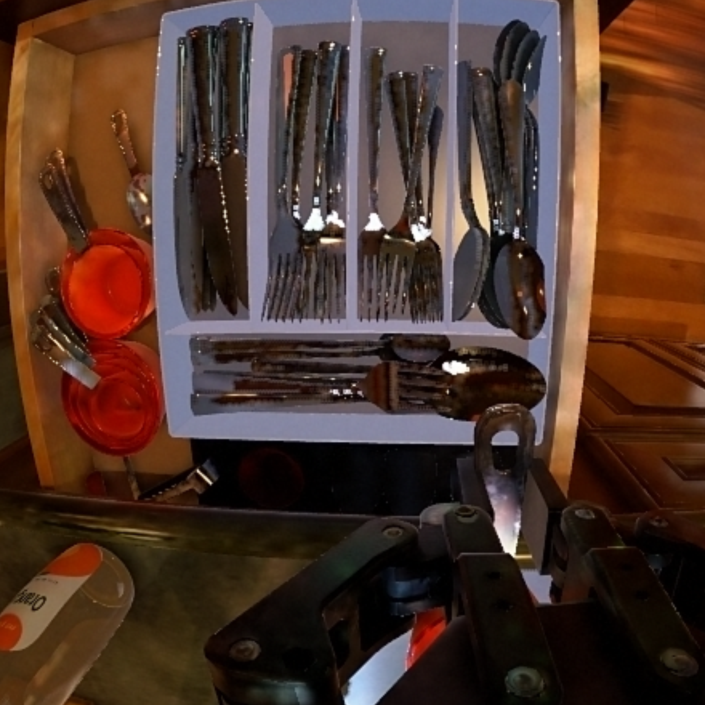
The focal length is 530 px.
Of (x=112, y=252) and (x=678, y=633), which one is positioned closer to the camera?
(x=678, y=633)

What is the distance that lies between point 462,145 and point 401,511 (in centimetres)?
29.6

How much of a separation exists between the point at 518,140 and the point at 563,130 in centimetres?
3.3

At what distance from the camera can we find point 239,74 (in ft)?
1.161

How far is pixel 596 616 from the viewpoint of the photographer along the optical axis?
0.267 ft

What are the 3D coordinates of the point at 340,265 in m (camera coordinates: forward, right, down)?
(0.389, -0.009, -0.065)

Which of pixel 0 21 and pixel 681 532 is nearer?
pixel 681 532

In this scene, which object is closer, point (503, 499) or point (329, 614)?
point (329, 614)

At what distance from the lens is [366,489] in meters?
0.427

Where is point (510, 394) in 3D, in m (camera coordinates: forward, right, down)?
(0.364, 0.113, 0.030)

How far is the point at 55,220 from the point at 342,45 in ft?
0.900

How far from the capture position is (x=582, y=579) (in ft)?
0.315

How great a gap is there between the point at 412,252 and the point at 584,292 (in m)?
0.126

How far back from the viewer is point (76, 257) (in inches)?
15.03

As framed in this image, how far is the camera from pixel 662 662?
6.0 cm

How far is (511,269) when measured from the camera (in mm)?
360

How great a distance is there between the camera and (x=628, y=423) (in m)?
0.479
